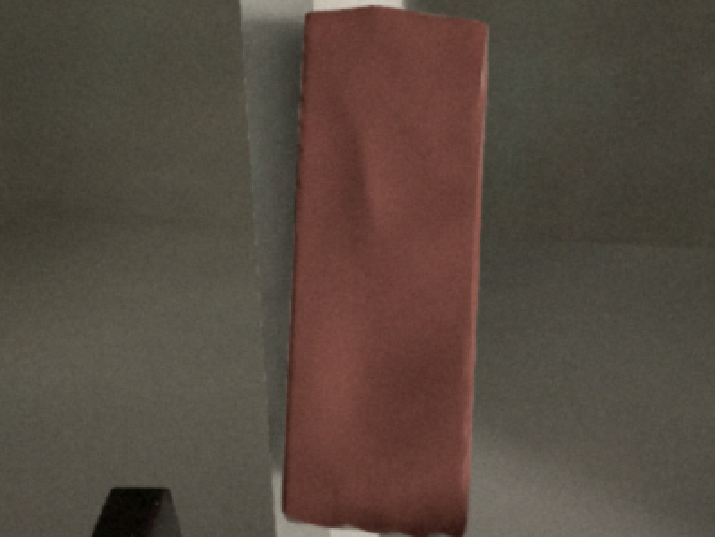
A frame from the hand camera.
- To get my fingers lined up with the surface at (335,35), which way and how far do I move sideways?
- left 1.7 cm
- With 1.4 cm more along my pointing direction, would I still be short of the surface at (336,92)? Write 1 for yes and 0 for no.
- 1
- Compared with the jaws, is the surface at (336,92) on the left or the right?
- left
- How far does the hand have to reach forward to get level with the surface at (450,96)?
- 2.8 cm
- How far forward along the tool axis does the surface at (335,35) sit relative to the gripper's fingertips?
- 3.4 cm
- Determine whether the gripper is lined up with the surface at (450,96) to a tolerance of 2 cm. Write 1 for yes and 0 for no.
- 0
